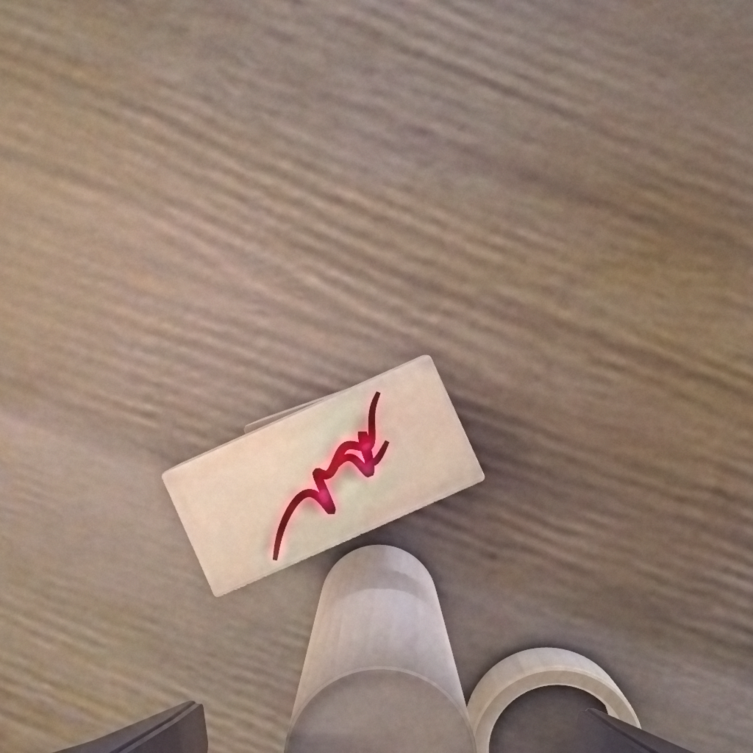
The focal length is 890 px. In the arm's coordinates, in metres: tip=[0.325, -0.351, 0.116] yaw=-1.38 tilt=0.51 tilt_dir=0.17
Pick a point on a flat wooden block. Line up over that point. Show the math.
Flat wooden block: at (276, 496)
Spot straight below the gripper: (386, 605)
Offset right in the picture ≈ -0.024 m
Offset up in the picture ≈ 0.035 m
Picture right, in the arm's axes = (cos(yaw), sin(yaw)) = (cos(-1.38), sin(-1.38)) = (0.190, -0.982)
Picture up, in the arm's axes = (-sin(yaw), cos(yaw)) = (0.982, 0.190)
Move = offset right * picture right + offset up * picture up = -0.024 * (0.190, -0.982) + 0.035 * (0.982, 0.190) = (0.030, 0.030) m
Goal = tip + move = (0.325, -0.351) + (0.030, 0.030) = (0.355, -0.321) m
Length of the move = sqrt(0.030^2 + 0.030^2) = 0.042 m
Lined up before the move (within 0.02 m)? 0.042 >= 0.02, so no
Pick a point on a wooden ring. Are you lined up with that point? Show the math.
Wooden ring: at (552, 665)
Spot straight below the gripper: (386, 605)
Offset right in the picture ≈ 0.040 m
Offset up in the picture ≈ -0.010 m
Picture right, in the arm's axes = (cos(yaw), sin(yaw)) = (cos(-1.38), sin(-1.38)) = (0.190, -0.982)
Picture up, in the arm's axes = (-sin(yaw), cos(yaw)) = (0.982, 0.190)
Move = offset right * picture right + offset up * picture up = 0.040 * (0.190, -0.982) + (-0.010) * (0.982, 0.190) = (-0.002, -0.041) m
Goal = tip + move = (0.325, -0.351) + (-0.002, -0.041) = (0.323, -0.392) m
Length of the move = sqrt((-0.002)^2 + (-0.041)^2) = 0.041 m
Lined up (within 0.02 m)? 0.041 >= 0.02, so no
